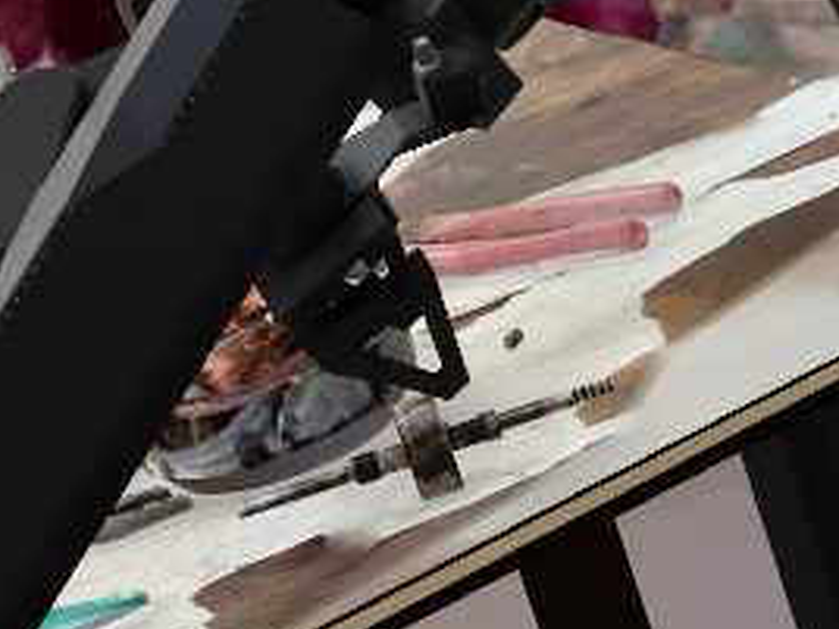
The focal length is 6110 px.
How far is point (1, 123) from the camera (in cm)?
265.2
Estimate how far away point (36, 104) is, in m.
2.655
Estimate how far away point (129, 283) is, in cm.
239.2
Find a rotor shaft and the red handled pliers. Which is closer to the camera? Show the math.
Rotor shaft: at (424, 455), depth ≈ 279.8 cm
Red handled pliers: at (527, 236), depth ≈ 307.8 cm
Comparison: 279.8 < 307.8
Closer to the camera: rotor shaft
